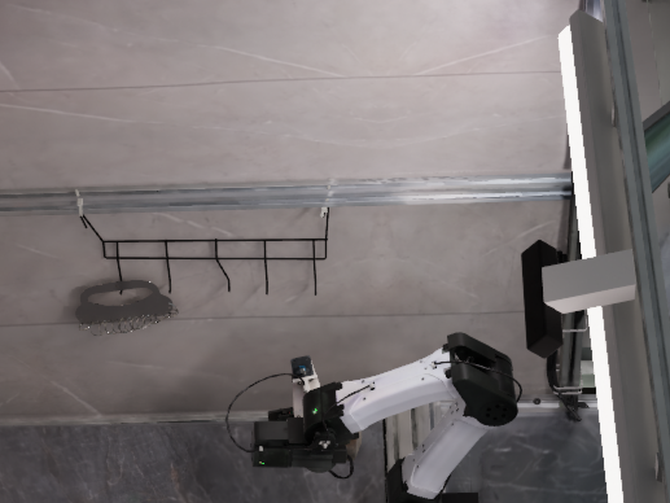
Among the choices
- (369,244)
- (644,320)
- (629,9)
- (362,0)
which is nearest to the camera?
(644,320)

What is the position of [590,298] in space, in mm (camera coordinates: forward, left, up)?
(3610, -314, -58)

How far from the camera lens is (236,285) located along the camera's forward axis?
455.6 centimetres

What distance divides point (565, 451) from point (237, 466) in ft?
1.706

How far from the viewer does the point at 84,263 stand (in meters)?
4.509

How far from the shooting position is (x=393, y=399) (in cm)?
423.7

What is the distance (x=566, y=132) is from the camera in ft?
14.236

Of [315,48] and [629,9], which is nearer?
[315,48]

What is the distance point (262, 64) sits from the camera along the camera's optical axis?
422.3 cm

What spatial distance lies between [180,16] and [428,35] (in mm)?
355

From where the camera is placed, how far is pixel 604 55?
396.2cm

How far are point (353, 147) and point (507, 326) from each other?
47.1cm

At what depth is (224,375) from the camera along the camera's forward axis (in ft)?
15.454

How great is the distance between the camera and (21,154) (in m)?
4.337

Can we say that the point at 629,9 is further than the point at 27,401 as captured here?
Yes

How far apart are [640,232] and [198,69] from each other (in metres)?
0.848

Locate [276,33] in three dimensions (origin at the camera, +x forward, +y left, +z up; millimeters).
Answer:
(4180, 83, 311)

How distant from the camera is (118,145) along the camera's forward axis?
4.330 m

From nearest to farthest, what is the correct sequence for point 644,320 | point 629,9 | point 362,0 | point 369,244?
point 644,320 → point 362,0 → point 369,244 → point 629,9

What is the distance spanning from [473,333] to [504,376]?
411 millimetres

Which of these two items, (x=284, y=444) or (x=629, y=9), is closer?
(x=284, y=444)

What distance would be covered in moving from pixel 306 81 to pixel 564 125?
0.392 m

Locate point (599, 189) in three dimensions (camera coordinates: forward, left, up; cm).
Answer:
(375.6, -33.9, 7.9)
